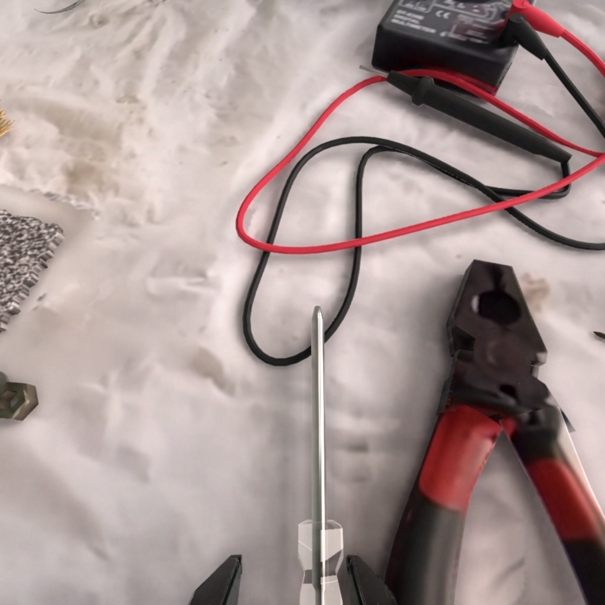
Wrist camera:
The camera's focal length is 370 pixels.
Question: What's the camera depth reading for the black test lead plug at pixel <529, 36>? Roughly is fine. Say it as you would aloud.
Answer: Eighteen centimetres.

Question: How far back from the lens is point <3, 214>? Roughly is fine. Say it as you would aloud.
Answer: Eighteen centimetres.

Question: What's the camera depth reading for the black test probe at pixel <459, 111>? Roughly is fine. Say it as you would aloud.
Answer: Nineteen centimetres.

Question: I need the actual distance from point <480, 64> to the metal hex nut at pixel <23, 390>, not the on-screen one. Roughly is fine. Say it as you would aloud.
Answer: Twenty-six centimetres.

Question: The metal hex nut at pixel <23, 390> — depth? Roughly is fine. Say it as you would aloud.
Answer: Fourteen centimetres.

Question: What's the distance between the black test probe at pixel <459, 111> and the black test lead plug at pixel <529, 36>? Roughly is fine. Say it as you would aloud.
Answer: Four centimetres.

Question: What's the distance to the clear screwdriver at pixel <321, 568> from the camera position? Roughly is fine. Say it as you would aloud.
Answer: Eleven centimetres.

